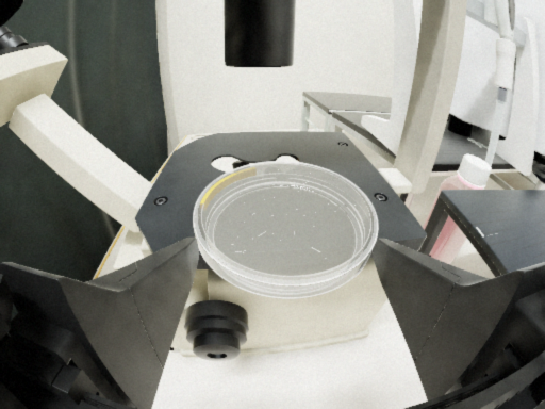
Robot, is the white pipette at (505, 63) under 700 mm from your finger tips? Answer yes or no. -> yes
